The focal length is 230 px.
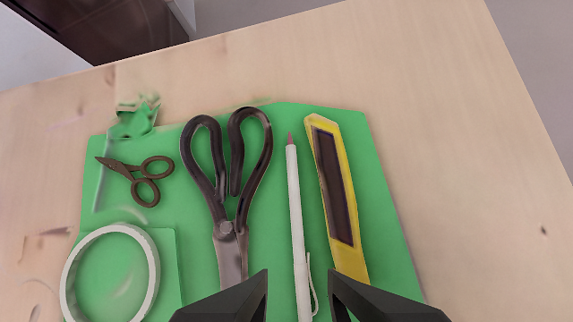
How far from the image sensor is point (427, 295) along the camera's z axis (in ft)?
0.579

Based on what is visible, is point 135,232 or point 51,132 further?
point 51,132

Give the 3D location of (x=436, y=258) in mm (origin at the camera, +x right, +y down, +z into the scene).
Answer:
(118, 77, 182)

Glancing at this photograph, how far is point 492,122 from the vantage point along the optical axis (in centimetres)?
20.1

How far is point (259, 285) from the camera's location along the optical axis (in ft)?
0.334

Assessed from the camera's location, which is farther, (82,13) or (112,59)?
(112,59)

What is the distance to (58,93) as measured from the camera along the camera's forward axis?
0.862ft

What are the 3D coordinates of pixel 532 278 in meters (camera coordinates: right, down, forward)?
(0.183, 0.088, 0.172)

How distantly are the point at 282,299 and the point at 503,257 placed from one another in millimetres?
174

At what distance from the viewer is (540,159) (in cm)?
19.0

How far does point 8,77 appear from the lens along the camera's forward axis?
35.4 cm

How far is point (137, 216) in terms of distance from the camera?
0.692 feet

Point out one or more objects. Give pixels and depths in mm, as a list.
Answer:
- small green scrap [136,122]: 233 mm
- large scissors [232,267]: 184 mm
- white marker pen [289,148]: 200 mm
- yellow utility knife [337,225]: 176 mm
- small dark scissors [111,164]: 220 mm
- white tape roll [67,284]: 193 mm

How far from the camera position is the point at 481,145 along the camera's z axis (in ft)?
0.650

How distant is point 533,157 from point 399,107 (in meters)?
0.112

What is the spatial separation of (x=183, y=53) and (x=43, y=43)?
374 millimetres

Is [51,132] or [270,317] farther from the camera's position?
[51,132]

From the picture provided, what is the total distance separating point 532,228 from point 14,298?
0.449 metres
